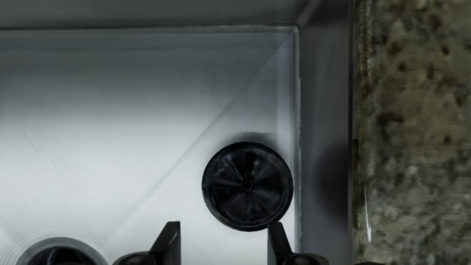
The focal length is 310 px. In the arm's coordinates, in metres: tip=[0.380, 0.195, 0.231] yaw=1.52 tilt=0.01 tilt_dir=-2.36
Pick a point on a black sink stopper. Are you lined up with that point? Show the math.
Black sink stopper: at (233, 197)
Spot straight below the gripper: (231, 173)
Error right in the image: about 0.001 m
Error up in the image: about -0.024 m
Image right, in the arm's axes = (cos(yaw), sin(yaw)) = (cos(1.52), sin(1.52)) = (0.051, 0.999)
Image up, in the arm's axes = (-sin(yaw), cos(yaw)) = (-0.999, 0.051)
Move = error right * image right + error up * image up = 0.001 * (0.051, 0.999) + (-0.024) * (-0.999, 0.051) = (0.024, 0.000) m
Target = tip + move = (0.380, 0.195) + (0.024, 0.000) = (0.404, 0.195) m
Length of the move = sqrt(0.024^2 + 0.000^2) = 0.024 m
Lined up (within 0.02 m)? 0.024 >= 0.02, so no
